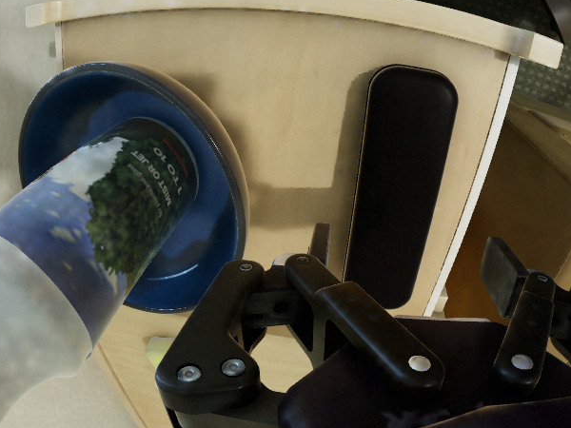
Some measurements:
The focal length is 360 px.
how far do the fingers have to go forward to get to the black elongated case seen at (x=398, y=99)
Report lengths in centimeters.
5.4 cm or so.
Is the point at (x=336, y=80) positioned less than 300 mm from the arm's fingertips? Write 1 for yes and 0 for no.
1
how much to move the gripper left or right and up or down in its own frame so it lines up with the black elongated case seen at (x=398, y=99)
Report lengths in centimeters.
Move 0.2 cm left and 6.4 cm up.
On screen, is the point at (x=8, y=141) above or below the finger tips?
In the photo, the point at (x=8, y=141) is above the finger tips.
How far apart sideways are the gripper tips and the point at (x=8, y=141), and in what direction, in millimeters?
Looks like 402 mm left.
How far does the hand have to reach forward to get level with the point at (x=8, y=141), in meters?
Around 0.109 m to go.
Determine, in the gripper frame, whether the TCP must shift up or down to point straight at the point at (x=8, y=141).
It's up.
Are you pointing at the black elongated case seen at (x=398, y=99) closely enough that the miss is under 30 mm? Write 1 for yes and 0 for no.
0
